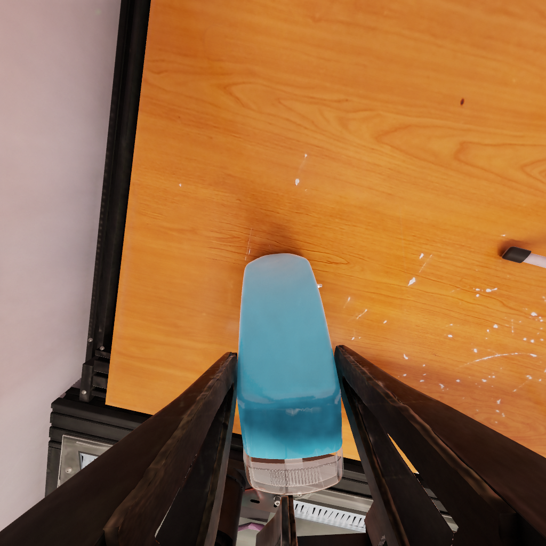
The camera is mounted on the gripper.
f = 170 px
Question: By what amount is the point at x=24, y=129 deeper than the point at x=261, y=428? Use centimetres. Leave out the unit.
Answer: 12.9

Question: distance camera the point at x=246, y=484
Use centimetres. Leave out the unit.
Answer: 27.9

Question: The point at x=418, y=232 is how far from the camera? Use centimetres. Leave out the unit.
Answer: 24.3

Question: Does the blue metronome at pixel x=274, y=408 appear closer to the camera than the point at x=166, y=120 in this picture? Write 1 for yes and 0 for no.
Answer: 1

